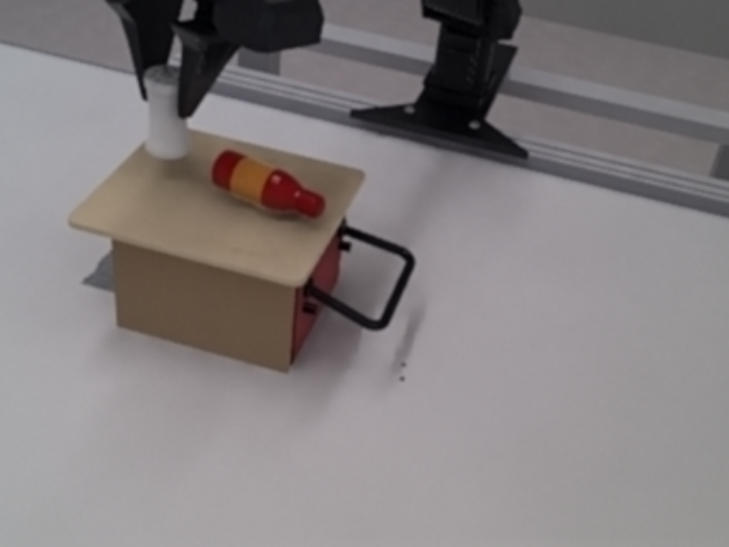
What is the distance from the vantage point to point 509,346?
29.19 inches

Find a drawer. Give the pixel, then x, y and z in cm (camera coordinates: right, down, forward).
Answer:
(326, 267), at (-2.8, -0.4, 72.6)

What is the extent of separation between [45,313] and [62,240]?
92mm

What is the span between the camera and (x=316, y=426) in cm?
65.5

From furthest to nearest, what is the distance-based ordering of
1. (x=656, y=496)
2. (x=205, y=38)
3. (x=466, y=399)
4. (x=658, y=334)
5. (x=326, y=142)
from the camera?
1. (x=326, y=142)
2. (x=658, y=334)
3. (x=466, y=399)
4. (x=656, y=496)
5. (x=205, y=38)

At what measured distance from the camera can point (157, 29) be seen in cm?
65.0

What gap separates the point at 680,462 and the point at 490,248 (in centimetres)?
25.4

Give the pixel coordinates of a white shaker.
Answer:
(157, 79)

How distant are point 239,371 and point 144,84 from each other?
205 mm

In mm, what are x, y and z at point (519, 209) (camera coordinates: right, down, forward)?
(141, -58, 897)

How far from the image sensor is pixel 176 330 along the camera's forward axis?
27.53 inches

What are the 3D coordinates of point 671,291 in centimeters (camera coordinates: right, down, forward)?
(25.4, 1.5, 81.9)

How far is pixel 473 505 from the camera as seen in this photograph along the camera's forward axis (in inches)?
24.22

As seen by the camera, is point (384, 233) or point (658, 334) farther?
point (384, 233)

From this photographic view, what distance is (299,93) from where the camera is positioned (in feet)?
3.319

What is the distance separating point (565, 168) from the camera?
95.4 centimetres

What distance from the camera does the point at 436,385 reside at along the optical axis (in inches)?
27.51

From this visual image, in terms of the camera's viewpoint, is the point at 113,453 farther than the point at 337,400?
No

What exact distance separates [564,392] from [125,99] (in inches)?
21.16
